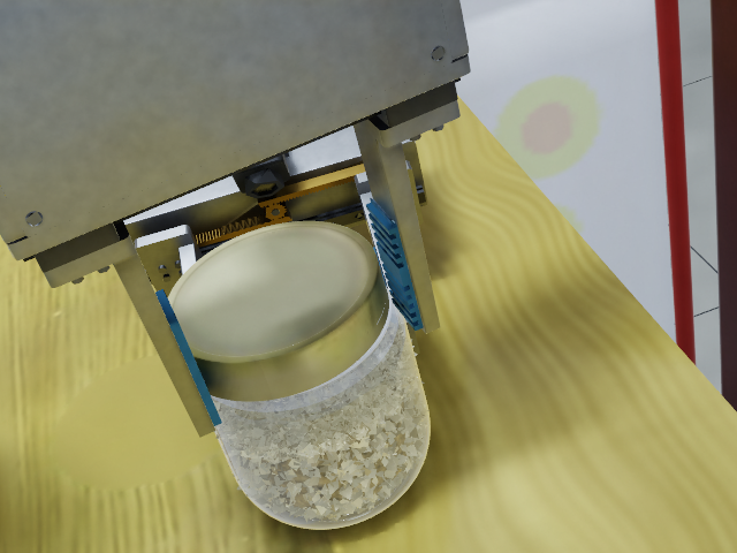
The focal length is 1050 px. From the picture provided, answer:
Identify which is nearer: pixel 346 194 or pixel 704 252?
pixel 346 194

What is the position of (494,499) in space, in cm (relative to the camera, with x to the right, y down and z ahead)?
(5.0, 8.8, 41.7)

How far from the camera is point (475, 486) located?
424 millimetres

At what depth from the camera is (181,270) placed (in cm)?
47.7

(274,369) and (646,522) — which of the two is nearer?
(274,369)

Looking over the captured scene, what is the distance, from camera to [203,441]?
1.574 ft

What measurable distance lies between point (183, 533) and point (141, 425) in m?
0.076

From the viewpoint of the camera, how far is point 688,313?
113.8cm

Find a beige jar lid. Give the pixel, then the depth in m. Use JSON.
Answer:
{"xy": [252, 349], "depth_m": 0.363}

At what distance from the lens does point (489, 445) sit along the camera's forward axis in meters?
0.440

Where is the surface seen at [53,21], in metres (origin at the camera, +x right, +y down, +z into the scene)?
(-0.079, -0.064, 0.261)

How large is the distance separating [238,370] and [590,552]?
14.6 centimetres

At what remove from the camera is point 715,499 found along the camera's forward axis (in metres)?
0.395

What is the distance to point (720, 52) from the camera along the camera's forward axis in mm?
529

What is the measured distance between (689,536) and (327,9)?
9.11 inches

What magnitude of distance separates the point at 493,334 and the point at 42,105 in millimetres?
275

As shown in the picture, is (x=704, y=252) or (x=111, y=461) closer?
(x=111, y=461)

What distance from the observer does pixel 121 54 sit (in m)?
0.272
